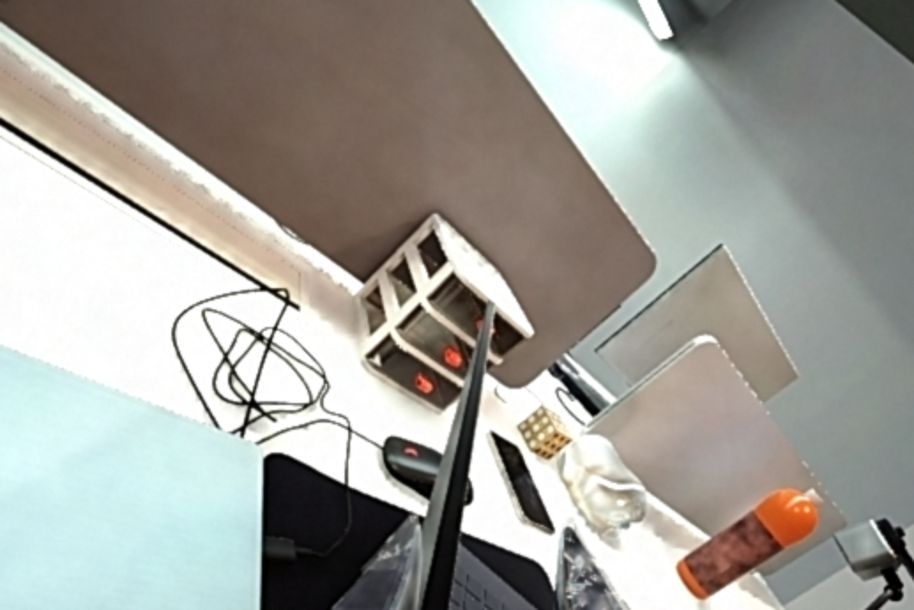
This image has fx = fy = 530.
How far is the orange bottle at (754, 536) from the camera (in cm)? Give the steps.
True size ≈ 29.9 cm
Edges: (682, 581), (819, 496)
Size in the image = √((819 - 682)² + (581 - 496)²) = 161 px
Depth = focal length × true size / size in the image = 530 × 29.9 / 161 = 98.4 cm
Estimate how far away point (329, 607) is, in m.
0.335
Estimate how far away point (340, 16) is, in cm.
52.9
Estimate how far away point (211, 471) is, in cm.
30.9
